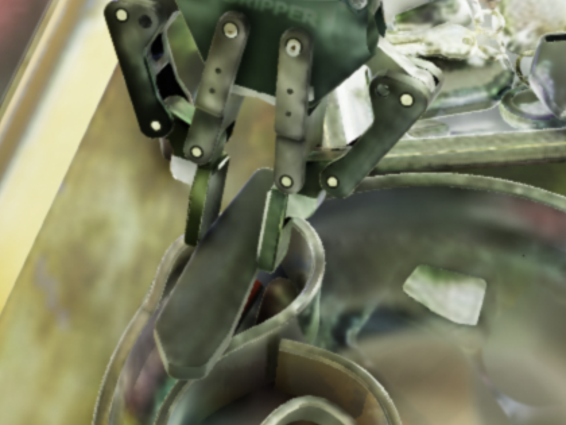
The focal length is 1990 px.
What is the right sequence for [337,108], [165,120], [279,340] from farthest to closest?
[337,108] → [279,340] → [165,120]

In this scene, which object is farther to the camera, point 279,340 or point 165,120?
point 279,340

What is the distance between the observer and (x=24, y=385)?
865 millimetres

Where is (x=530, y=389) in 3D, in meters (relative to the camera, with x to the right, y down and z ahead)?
(0.107, 0.077, 0.863)

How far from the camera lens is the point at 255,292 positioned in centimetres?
87.3

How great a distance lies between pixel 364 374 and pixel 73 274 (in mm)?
157

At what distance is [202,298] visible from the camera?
0.785m

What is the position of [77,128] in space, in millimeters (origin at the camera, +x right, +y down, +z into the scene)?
(-198, -81, 1913)

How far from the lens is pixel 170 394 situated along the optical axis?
0.806 meters

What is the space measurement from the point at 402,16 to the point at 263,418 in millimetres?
235

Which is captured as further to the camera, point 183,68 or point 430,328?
point 183,68

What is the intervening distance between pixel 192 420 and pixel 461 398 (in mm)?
119

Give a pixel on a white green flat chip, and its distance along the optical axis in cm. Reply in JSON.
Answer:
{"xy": [454, 293], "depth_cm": 88.6}

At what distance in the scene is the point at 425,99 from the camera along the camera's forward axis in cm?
74.2

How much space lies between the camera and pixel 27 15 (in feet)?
6.235

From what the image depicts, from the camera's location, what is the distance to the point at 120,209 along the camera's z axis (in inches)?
36.37

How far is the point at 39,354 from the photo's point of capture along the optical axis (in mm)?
875

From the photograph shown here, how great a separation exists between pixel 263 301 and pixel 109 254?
84mm
